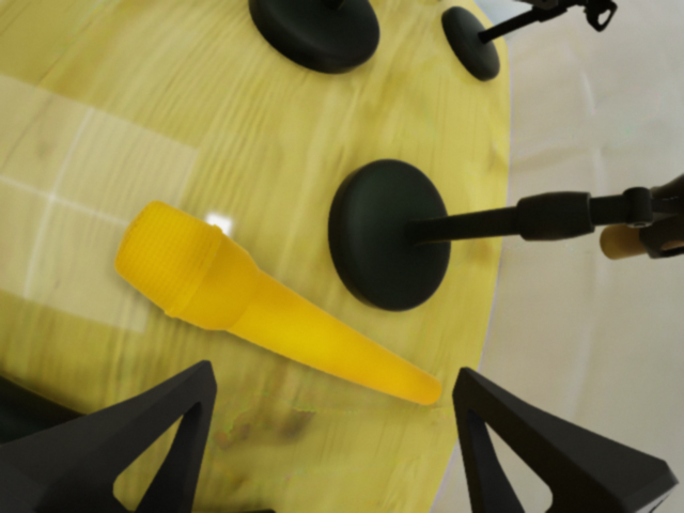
[INFO] the yellow microphone at 179,276 distance from viewpoint: 11.4 cm
[INFO] the black microphone stand at 475,41 distance to camera: 30.9 cm
[INFO] point 674,193/point 353,63 farther from lens: point 353,63
[INFO] point 417,395 camera depth: 21.5 cm
